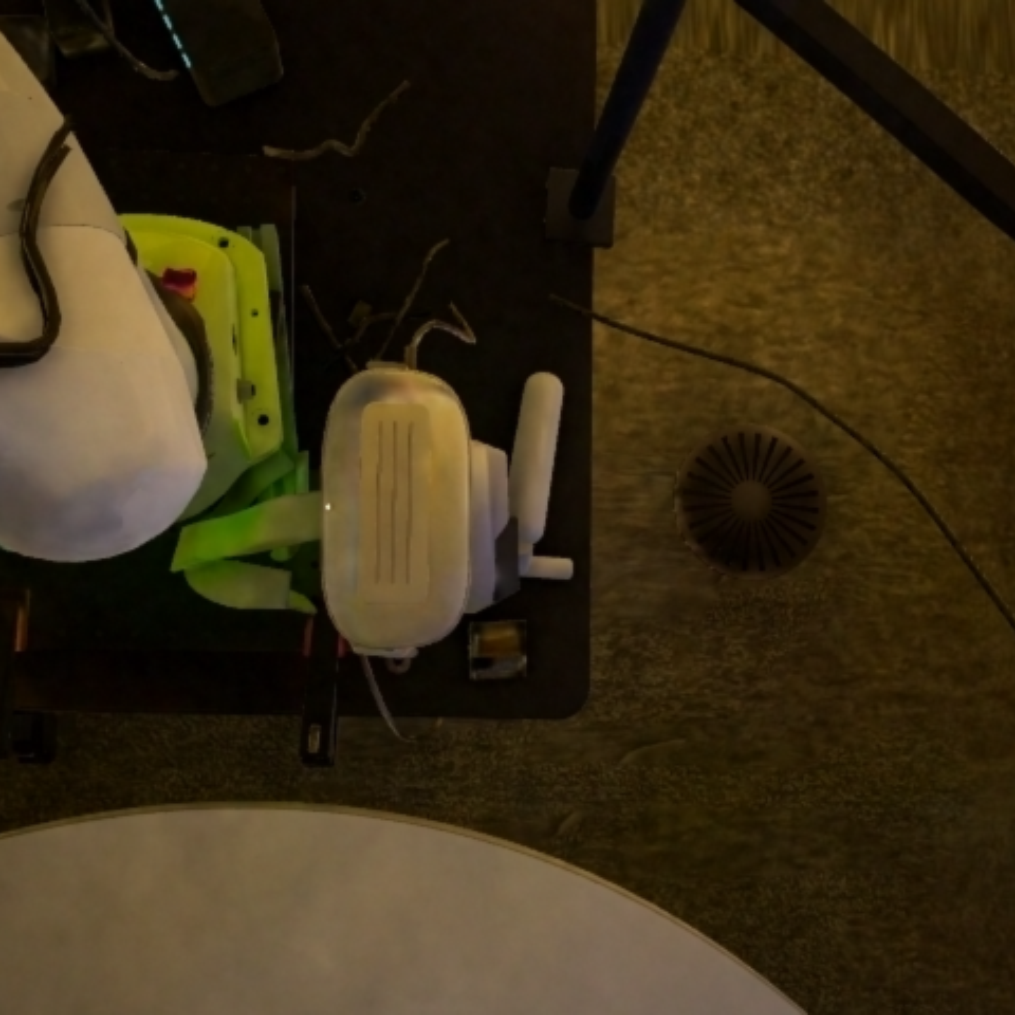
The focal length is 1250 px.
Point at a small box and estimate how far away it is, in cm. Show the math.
Pixel: (502, 650)
Opposite edges: (469, 649), (526, 649)
Span in pixels = 526 − 469 = 57 px
True span ≈ 4.3 cm
Depth = focal length × true span ÷ span in pixels = 1250 × 4.3 ÷ 57 = 94.3 cm
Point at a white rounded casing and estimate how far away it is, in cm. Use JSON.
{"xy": [368, 531], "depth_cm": 73.0}
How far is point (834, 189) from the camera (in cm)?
184.0
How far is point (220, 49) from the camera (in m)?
0.922
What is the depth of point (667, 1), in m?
0.671
